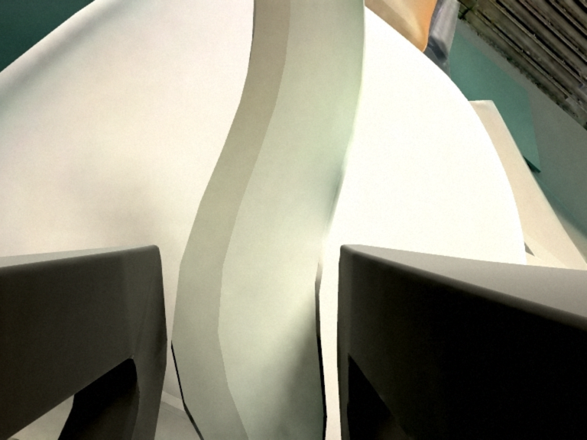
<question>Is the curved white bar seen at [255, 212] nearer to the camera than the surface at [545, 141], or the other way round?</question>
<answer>The curved white bar seen at [255, 212].</answer>
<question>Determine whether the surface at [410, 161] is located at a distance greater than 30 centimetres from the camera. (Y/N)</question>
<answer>N.</answer>
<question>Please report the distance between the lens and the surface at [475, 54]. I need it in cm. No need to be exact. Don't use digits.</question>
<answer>Eighty-four centimetres.</answer>
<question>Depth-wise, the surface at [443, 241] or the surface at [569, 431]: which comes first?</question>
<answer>The surface at [569, 431].</answer>
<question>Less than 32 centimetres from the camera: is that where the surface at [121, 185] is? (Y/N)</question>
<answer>Y.</answer>
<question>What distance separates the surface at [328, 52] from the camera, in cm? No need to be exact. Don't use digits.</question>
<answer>Nine centimetres.</answer>
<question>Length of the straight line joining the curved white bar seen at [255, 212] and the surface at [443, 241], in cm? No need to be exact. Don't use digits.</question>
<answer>Fourteen centimetres.</answer>
